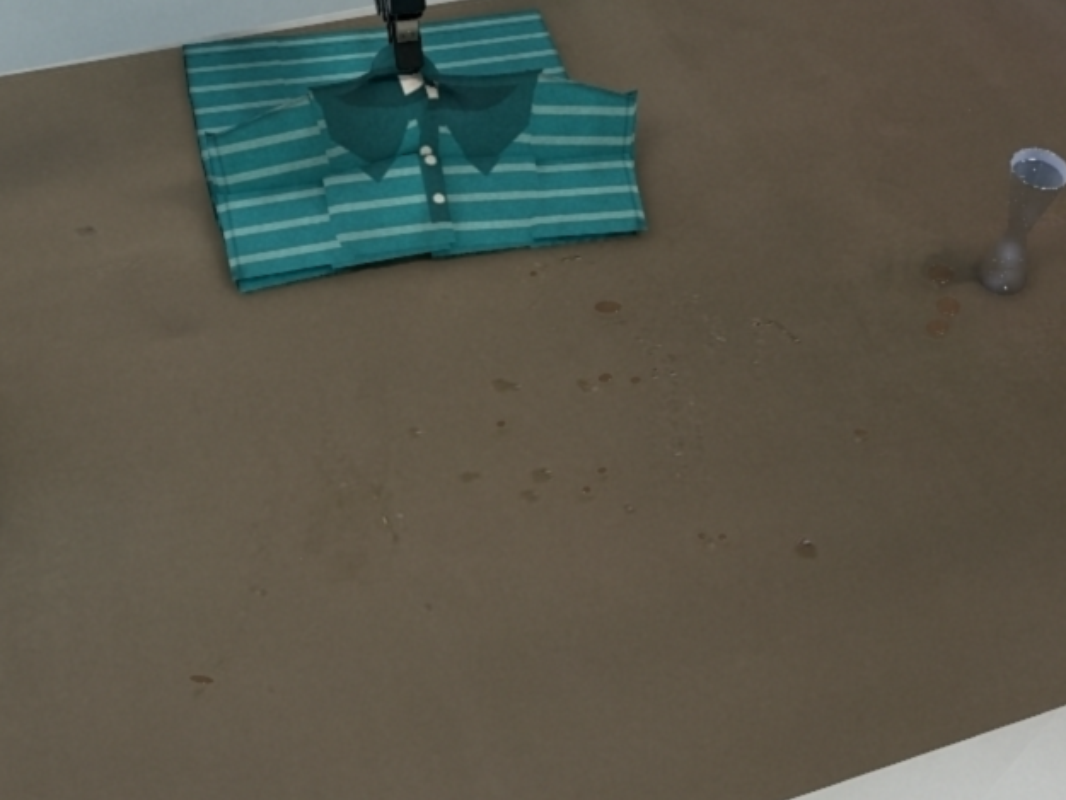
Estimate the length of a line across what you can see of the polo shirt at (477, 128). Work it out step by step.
Physical span ≈ 34.6 cm
Edge pixels: (202, 169), (635, 106)
Apparent span = √((635 − 202)² + (169 − 106)²) = 438 px
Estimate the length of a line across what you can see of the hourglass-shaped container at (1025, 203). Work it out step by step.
Physical span ≈ 12.4 cm
Edge pixels: (989, 291), (1048, 150)
Apparent span = √((1048 − 989)² + (291 − 150)²) = 153 px
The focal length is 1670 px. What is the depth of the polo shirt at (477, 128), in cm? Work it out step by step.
Distance = focal length × physical span / apparent span = 1670 × 34.6 / 438 = 131.9 cm
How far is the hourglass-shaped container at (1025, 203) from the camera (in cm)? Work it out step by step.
Distance = focal length × physical span / apparent span = 1670 × 12.4 / 153 = 135.3 cm
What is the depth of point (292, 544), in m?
1.102
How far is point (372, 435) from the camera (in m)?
1.170
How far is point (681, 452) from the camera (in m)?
1.181
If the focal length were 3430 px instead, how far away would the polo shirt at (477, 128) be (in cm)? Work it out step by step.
Distance = focal length × physical span / apparent span = 3430 × 34.6 / 438 = 271.0 cm
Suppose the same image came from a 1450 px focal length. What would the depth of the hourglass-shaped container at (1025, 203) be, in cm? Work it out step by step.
Distance = focal length × physical span / apparent span = 1450 × 12.4 / 153 = 117.5 cm
